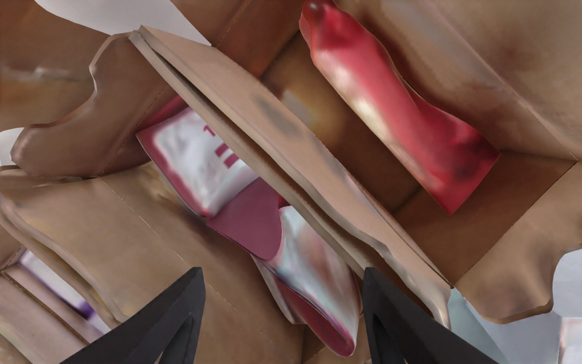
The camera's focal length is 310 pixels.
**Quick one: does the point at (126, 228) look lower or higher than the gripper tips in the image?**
Higher.

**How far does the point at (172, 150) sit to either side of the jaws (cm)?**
8.2 cm left.

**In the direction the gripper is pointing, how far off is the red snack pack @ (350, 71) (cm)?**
12.8 cm.

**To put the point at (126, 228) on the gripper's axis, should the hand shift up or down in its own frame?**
Down.

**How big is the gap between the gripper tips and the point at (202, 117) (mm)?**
81 mm.

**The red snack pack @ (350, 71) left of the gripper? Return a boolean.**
False

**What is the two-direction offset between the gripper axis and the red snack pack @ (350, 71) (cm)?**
4.2 cm right / 5.2 cm up.

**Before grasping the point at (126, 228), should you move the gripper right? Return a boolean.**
False

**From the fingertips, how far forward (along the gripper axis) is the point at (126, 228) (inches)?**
3.4 in.

